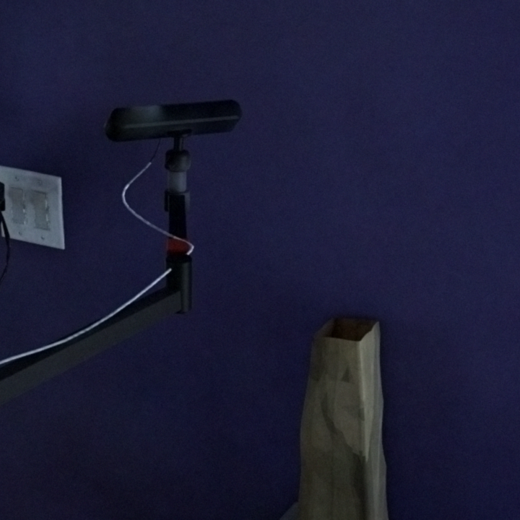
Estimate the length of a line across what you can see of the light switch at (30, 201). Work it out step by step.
Physical span ≈ 12.5 cm
Edge pixels: (29, 170), (32, 242)
Span in the image = √((32 - 29)² + (242 - 170)²) = 72 px
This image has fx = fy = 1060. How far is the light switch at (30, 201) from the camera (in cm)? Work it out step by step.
Distance = focal length × physical span / span in the image = 1060 × 12.5 / 72 = 184.0 cm
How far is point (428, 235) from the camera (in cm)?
147.2
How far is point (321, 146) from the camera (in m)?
1.50
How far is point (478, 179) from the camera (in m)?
1.41
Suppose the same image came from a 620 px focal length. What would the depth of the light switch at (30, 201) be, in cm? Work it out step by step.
Distance = focal length × physical span / span in the image = 620 × 12.5 / 72 = 107.6 cm
